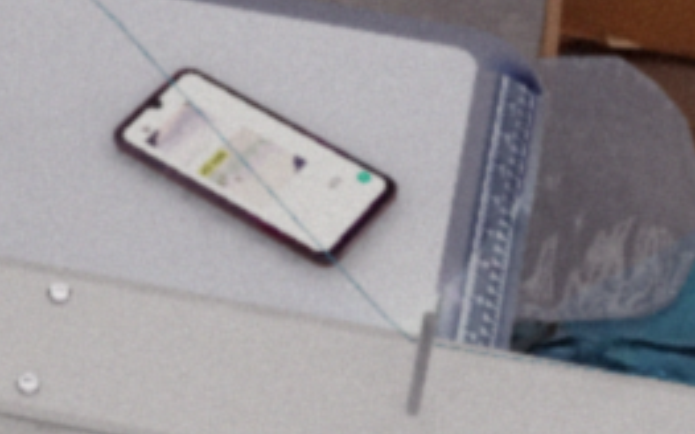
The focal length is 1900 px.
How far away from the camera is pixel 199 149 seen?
1.115m

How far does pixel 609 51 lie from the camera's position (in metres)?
1.684

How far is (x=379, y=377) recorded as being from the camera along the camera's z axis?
555mm

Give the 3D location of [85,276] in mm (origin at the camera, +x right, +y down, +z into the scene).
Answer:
(-80, 18, 578)

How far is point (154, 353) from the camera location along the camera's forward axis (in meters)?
0.554

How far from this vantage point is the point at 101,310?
0.562m

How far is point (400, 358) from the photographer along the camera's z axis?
0.560 meters

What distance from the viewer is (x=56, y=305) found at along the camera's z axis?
56.2cm

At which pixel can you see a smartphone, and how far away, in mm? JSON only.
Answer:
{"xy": [313, 191], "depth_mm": 1101}

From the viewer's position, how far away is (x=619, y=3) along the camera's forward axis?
164.5cm
